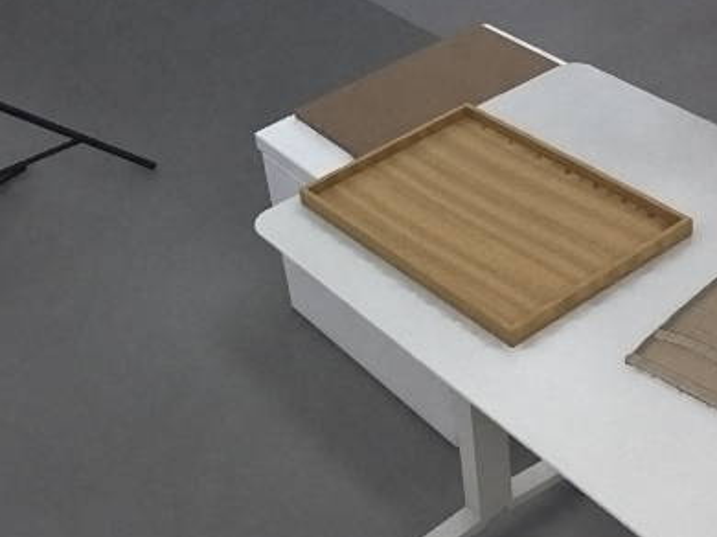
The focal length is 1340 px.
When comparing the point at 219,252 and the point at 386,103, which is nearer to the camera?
the point at 386,103

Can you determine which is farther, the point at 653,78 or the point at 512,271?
the point at 653,78

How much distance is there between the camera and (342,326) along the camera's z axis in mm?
2705

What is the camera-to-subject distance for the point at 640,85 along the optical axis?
3437 mm

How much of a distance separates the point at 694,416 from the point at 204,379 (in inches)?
58.91

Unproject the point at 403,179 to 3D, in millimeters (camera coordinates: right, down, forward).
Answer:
(61, -121, 1822)

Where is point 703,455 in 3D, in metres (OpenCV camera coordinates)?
(0.350, 0.189, 1.371)

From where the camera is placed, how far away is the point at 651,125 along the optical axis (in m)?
1.869

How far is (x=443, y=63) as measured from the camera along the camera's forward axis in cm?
271.4

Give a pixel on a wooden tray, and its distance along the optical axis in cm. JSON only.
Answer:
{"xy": [598, 282], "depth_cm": 158.2}

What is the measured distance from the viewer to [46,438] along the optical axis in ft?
8.767

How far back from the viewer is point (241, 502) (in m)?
2.473

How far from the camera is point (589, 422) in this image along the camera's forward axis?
1427 mm

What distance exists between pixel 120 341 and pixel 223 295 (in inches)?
9.79

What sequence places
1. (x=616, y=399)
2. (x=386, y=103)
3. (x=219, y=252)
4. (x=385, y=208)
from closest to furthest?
(x=616, y=399) → (x=385, y=208) → (x=386, y=103) → (x=219, y=252)

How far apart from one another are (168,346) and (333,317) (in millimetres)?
382

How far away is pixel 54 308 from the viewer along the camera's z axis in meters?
3.005

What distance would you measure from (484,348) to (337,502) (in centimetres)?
98.2
